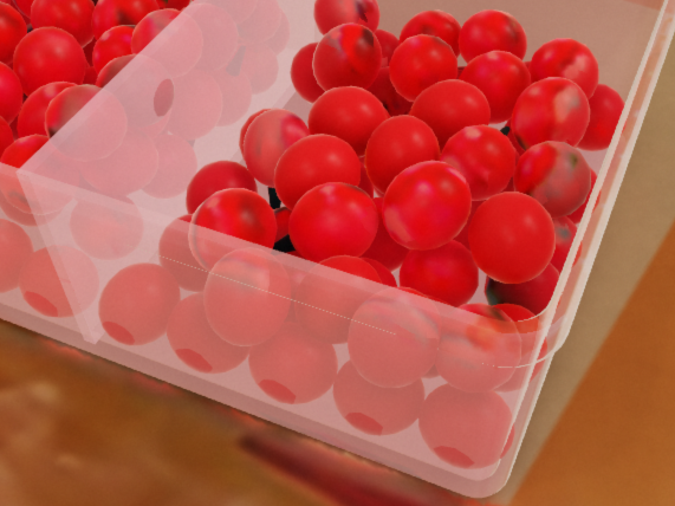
Find the depth of the surface at <299, 162>. I need it in inches. Reply in plain English. Answer: The surface at <299, 162> lies at roughly 5.5 inches from the camera.
What's the depth of the surface at <644, 285> in this frame in inches? Reply in plain English. Answer: The depth of the surface at <644, 285> is 6.0 inches.
camera to the surface at <75, 17> distance pls
I need it in inches. Reply in plain English. Answer: From the viewpoint of this photo, the surface at <75, 17> is 6.7 inches away.
What's the distance from my viewpoint to the surface at <602, 298> in inches? Reply in plain English. Answer: The surface at <602, 298> sits 5.9 inches from the camera.
The surface at <564, 160> is how far from the surface at <75, 17> in inches? Reply in plain English. Answer: The surface at <564, 160> lies at a distance from the surface at <75, 17> of about 3.7 inches.
the depth at the surface at <504, 63> in inches? Reply in plain English. Answer: The distance from the camera to the surface at <504, 63> is 6.1 inches.
For this image, determine the depth of the surface at <564, 160>. I need it in inches. Reply in plain English. Answer: From the lens, the surface at <564, 160> is about 5.5 inches away.
does the camera sit more than 3 inches from the surface at <442, 112>
(Y/N) Answer: Y
